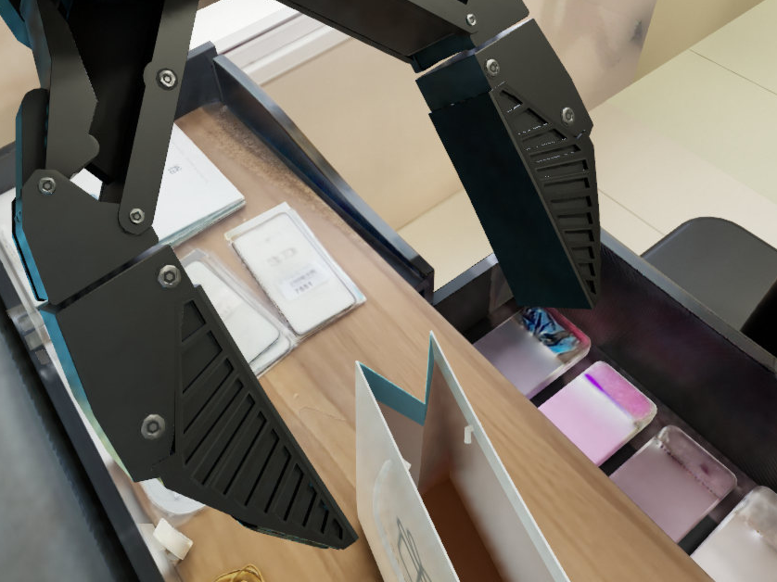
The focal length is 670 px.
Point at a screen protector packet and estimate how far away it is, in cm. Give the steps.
Location: (270, 254)
Edge pixels: (266, 290), (318, 253)
Apparent size = √((318 − 266)² + (290 − 253)²) = 64 px
Physical size ≈ 6.7 cm
Depth = focal length × physical size ÷ apparent size = 670 × 6.7 ÷ 64 = 70.1 cm
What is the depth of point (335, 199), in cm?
74.3
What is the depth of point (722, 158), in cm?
166.5
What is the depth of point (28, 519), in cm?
38.5
